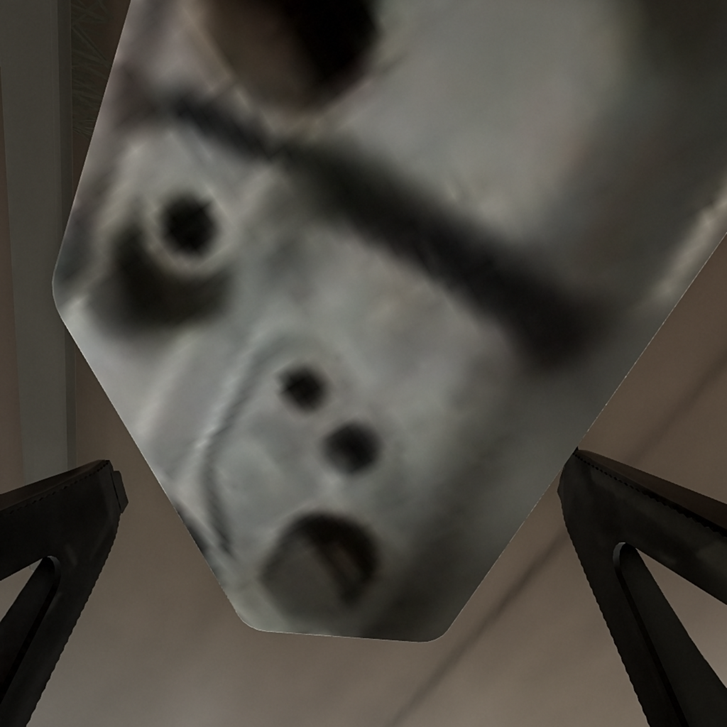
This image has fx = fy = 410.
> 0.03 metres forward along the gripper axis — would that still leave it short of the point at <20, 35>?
No
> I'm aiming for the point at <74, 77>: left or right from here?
Confirmed: left.
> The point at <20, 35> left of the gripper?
Yes
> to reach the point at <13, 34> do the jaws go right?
No
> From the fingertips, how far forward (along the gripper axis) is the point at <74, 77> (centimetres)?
Looks like 2.9 centimetres.
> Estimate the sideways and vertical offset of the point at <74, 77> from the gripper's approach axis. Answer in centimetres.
Move 5.3 centimetres left and 7.7 centimetres up.
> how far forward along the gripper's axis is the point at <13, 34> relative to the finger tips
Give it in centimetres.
Still 1.9 centimetres.
